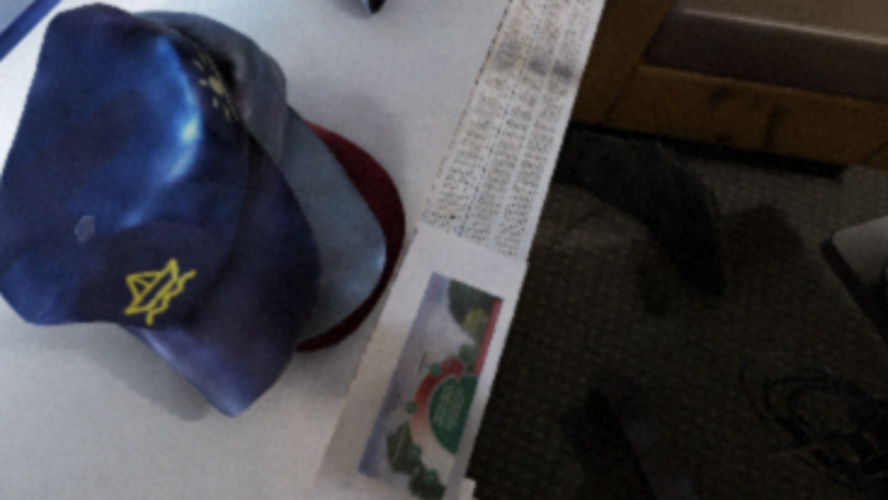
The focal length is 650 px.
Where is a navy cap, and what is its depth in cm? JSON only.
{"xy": [156, 168], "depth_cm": 35.0}
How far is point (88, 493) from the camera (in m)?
0.399
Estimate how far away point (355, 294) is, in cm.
43.1
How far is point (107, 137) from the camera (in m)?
0.375
